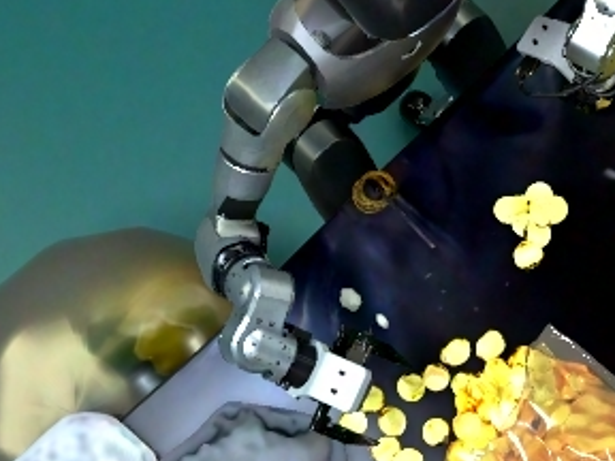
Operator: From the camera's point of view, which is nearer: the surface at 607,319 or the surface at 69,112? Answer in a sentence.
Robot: Of the surface at 607,319 and the surface at 69,112, the shallower in depth is the surface at 607,319.
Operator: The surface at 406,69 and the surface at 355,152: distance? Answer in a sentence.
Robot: A straight line from the surface at 406,69 to the surface at 355,152 would be 0.33 metres long.
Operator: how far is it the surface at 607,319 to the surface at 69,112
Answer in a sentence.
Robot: The surface at 607,319 and the surface at 69,112 are 1.31 metres apart.
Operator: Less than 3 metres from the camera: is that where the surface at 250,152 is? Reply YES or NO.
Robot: YES
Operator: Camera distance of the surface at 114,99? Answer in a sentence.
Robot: From the lens, the surface at 114,99 is about 2.74 metres away.
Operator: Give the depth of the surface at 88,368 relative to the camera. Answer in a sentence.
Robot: From the lens, the surface at 88,368 is about 1.92 metres away.
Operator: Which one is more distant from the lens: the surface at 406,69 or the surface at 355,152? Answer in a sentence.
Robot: Of the pair the surface at 406,69 and the surface at 355,152, the one farther out is the surface at 355,152.
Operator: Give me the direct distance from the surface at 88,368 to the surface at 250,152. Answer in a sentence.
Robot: A straight line from the surface at 88,368 to the surface at 250,152 would be 0.49 metres long.
